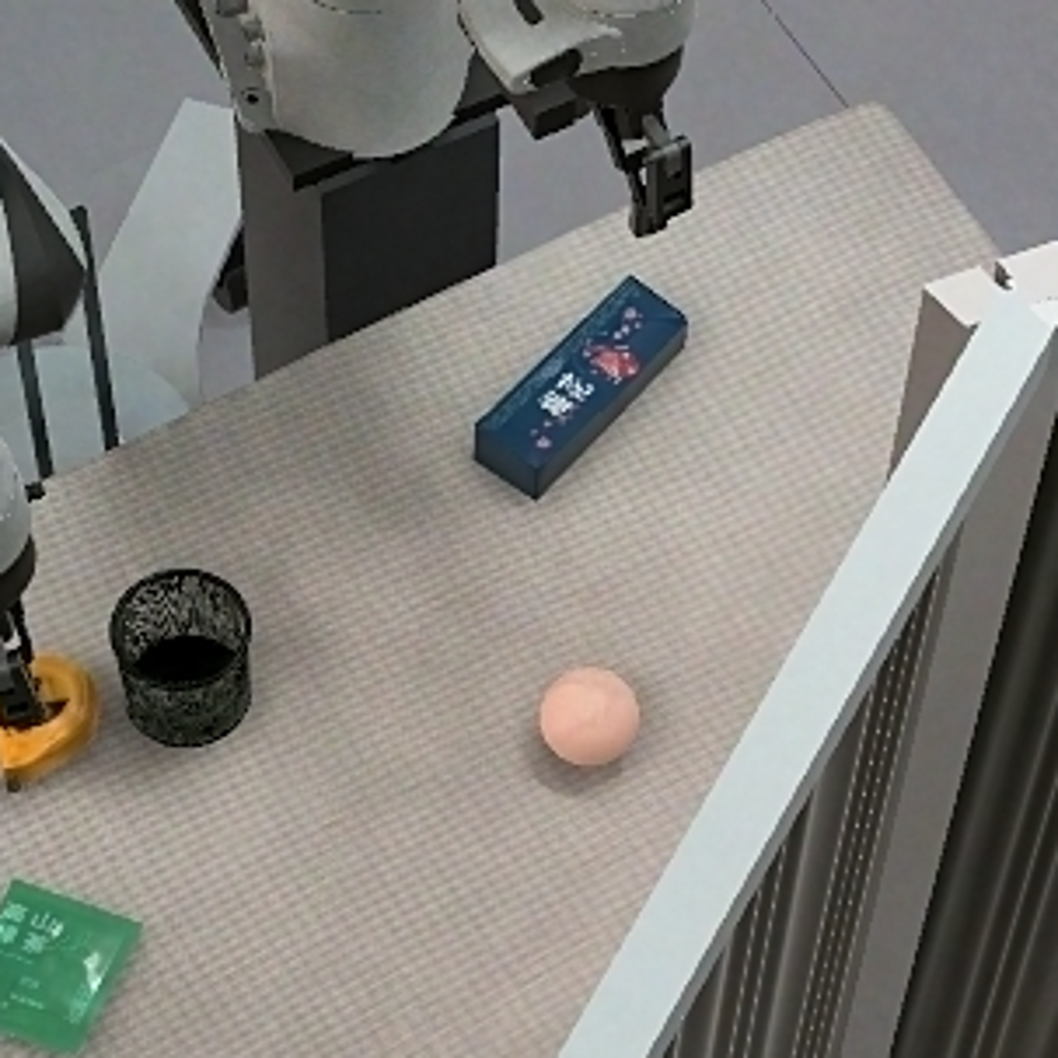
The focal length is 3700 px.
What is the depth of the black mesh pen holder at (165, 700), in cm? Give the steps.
Actual span: about 7.9 cm
Opposite edges: (115, 658), (247, 658)
Span in pixels = 247 - 115 = 132 px
Depth = focal length * actual span / span in pixels = 3700 * 7.9 / 132 = 221.4 cm
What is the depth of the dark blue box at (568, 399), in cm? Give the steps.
Actual span: about 16.8 cm
Opposite edges: (494, 474), (666, 302)
Span in pixels = sqrt((666 - 494)^2 + (474 - 302)^2) = 243 px
Depth = focal length * actual span / span in pixels = 3700 * 16.8 / 243 = 255.8 cm
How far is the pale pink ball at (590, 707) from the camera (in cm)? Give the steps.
Actual span: about 6.1 cm
Opposite edges: (590, 667), (590, 764)
Span in pixels = 764 - 667 = 97 px
Depth = focal length * actual span / span in pixels = 3700 * 6.1 / 97 = 232.7 cm
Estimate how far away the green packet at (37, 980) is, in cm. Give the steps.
Actual span: about 9.3 cm
Opposite edges: (10, 1033), (78, 901)
Span in pixels = sqrt((78 - 10)^2 + (1033 - 901)^2) = 148 px
Depth = focal length * actual span / span in pixels = 3700 * 9.3 / 148 = 232.5 cm
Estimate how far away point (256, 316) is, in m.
2.874
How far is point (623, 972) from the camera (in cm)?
115.4
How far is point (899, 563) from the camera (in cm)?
124.1
